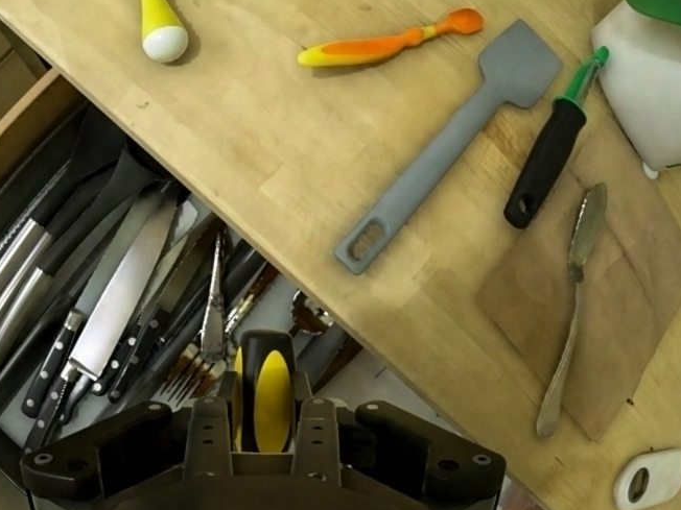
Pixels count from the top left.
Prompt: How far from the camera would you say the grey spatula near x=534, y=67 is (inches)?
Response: about 12.7 inches

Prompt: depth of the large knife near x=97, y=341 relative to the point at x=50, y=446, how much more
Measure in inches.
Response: about 10.9 inches

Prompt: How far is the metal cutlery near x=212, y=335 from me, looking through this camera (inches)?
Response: about 16.1 inches

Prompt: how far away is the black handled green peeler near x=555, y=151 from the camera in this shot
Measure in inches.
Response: about 11.7 inches

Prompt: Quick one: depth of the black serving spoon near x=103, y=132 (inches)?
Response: about 15.9 inches

